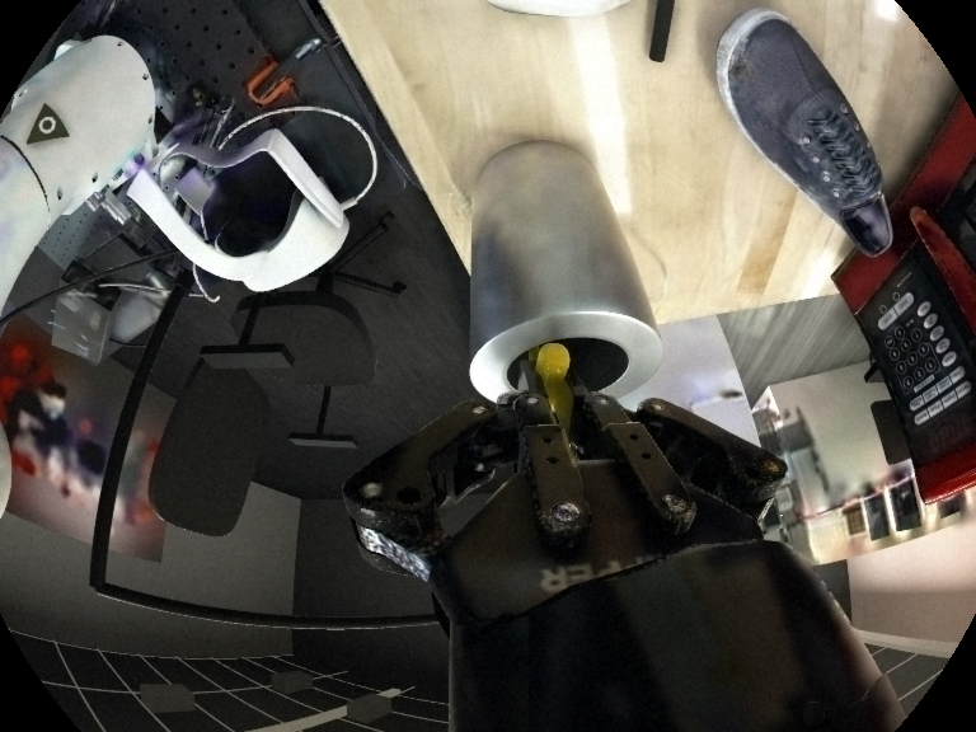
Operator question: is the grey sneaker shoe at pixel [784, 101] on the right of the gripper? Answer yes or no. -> yes
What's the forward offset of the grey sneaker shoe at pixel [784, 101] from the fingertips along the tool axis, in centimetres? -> roughly 2.4 centimetres
